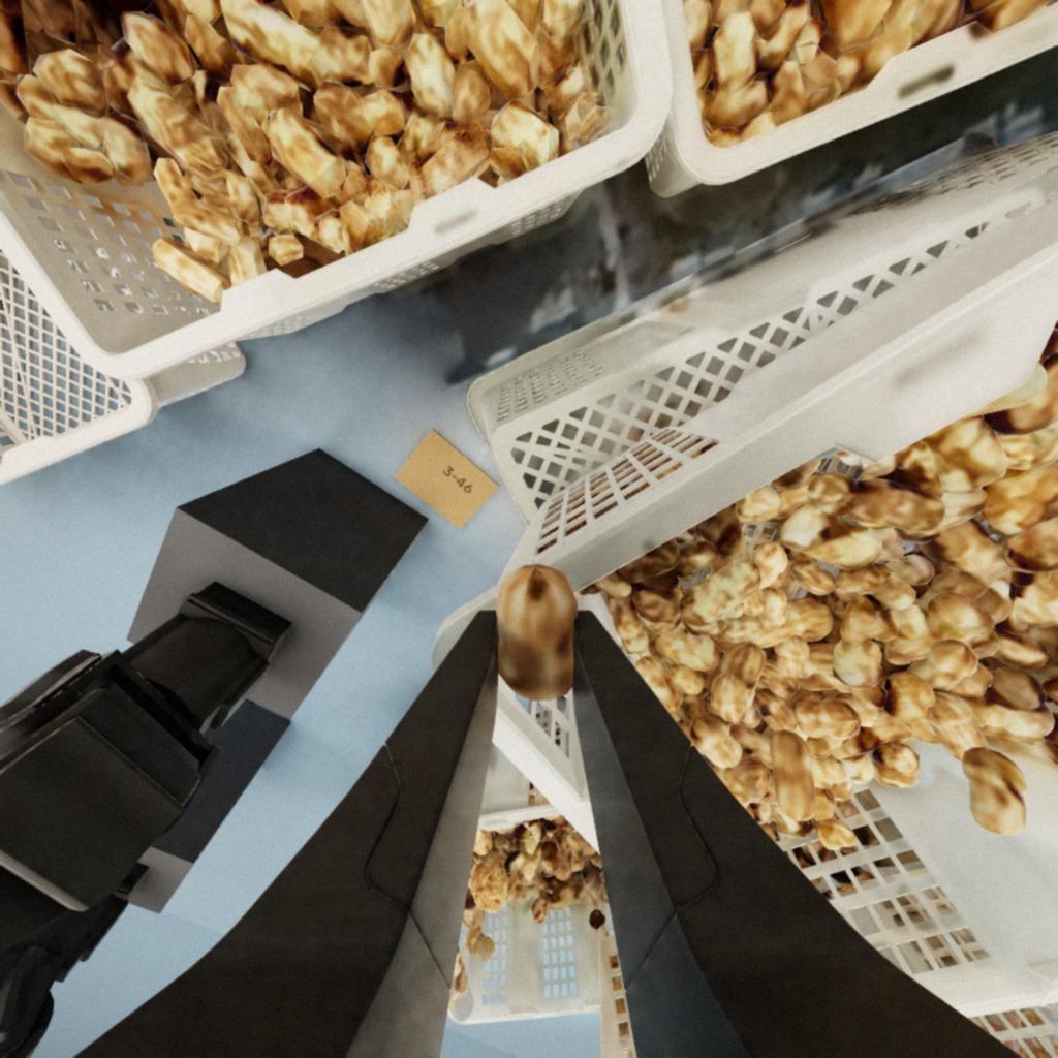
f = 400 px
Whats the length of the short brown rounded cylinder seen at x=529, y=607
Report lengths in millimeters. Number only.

28

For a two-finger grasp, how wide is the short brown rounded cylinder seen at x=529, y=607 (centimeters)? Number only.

1.6

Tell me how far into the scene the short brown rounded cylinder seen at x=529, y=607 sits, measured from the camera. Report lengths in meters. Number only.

0.077

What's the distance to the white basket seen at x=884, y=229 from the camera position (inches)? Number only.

10.0

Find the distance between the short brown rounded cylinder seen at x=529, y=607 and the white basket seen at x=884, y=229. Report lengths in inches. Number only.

13.9

